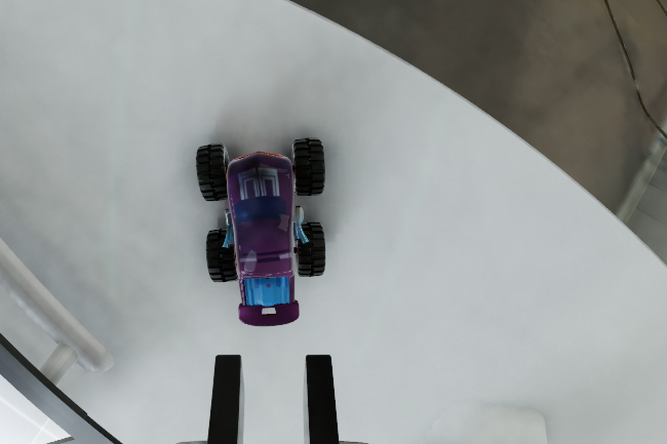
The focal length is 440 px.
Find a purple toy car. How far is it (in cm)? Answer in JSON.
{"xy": [257, 267], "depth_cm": 16.7}
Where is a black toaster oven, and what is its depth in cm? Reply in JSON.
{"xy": [24, 414], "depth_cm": 20.8}
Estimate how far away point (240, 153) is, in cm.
19.8
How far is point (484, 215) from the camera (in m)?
0.212
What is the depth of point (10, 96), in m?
0.181
